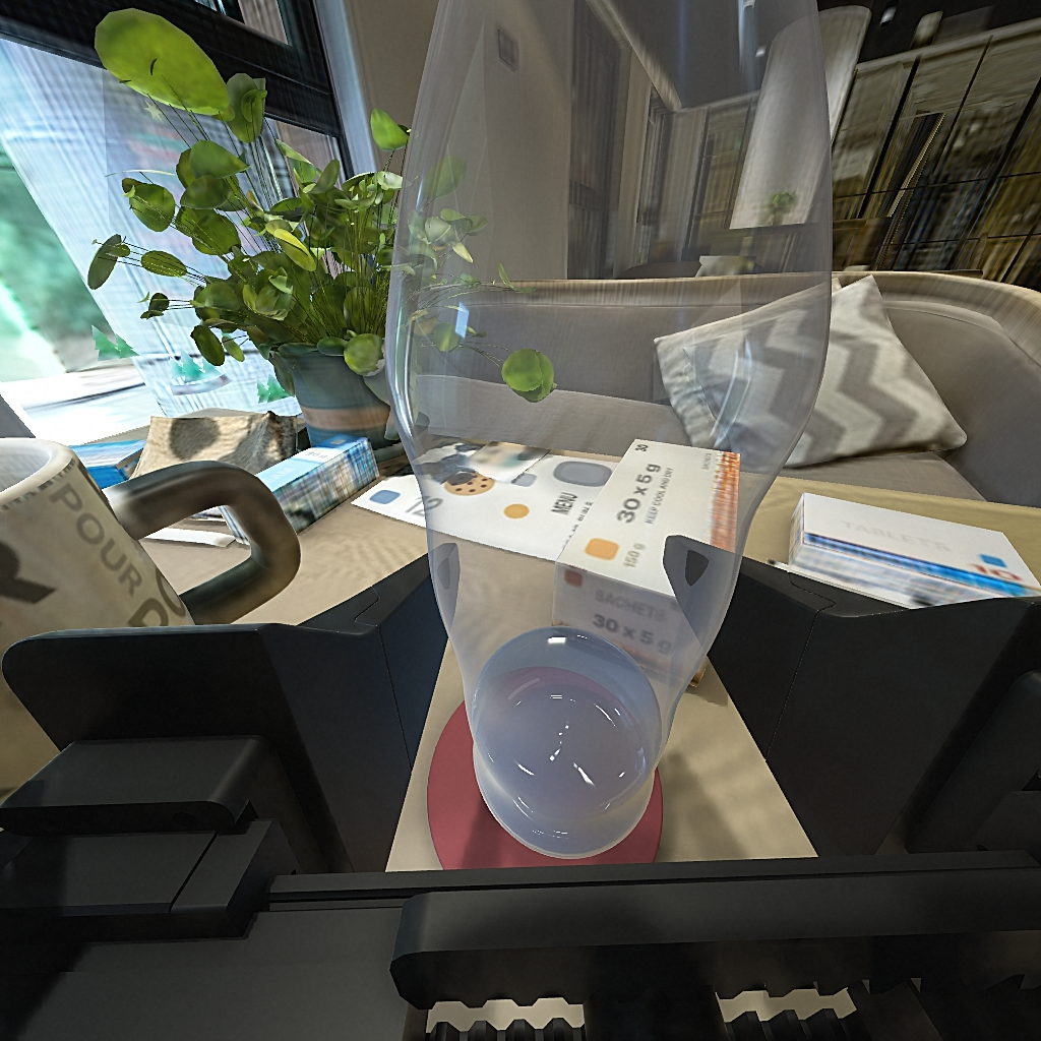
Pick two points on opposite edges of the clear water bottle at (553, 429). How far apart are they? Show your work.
Real size: about 4.8 cm
Endpoints: (397, 429), (804, 429)
Size in pixels = 804 - 397 = 407 px
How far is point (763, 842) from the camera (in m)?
0.126
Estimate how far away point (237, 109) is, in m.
0.308
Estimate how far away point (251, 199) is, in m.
0.307
